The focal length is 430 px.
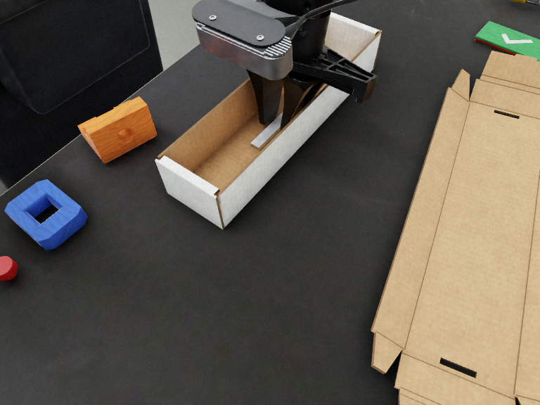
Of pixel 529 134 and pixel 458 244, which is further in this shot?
pixel 529 134

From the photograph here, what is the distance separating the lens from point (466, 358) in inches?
12.11

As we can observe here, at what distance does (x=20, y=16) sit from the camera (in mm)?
526

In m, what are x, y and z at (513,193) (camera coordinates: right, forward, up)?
(0.219, 0.390, 0.008)

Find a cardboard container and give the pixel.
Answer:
(221,161)

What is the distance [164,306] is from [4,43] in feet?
1.363

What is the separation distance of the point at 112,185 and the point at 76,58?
1.025 ft

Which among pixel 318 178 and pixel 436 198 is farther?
pixel 318 178

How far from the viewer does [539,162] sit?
41.0cm

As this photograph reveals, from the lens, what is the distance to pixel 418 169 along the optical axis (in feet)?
1.352

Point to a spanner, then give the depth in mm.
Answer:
(264, 134), 431 mm

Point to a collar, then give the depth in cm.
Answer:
(77, 218), 37.2 cm

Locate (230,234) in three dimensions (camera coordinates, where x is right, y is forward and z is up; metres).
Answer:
(-0.034, 0.375, -0.028)

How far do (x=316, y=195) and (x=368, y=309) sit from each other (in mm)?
114

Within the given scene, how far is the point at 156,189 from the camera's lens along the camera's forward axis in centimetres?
40.5

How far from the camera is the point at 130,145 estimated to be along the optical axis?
425mm

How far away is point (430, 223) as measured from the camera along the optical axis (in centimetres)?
36.9

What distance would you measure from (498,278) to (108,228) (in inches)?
12.88

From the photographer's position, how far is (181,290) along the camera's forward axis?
346 mm

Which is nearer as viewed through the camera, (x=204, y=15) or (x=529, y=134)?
(x=204, y=15)
